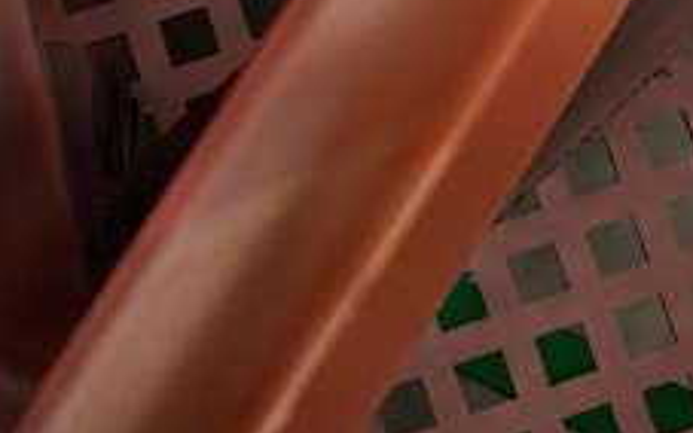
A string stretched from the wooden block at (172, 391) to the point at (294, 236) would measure 0.031 metres.
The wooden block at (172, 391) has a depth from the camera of 0.345 metres.
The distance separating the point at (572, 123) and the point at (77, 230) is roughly 0.086 metres.
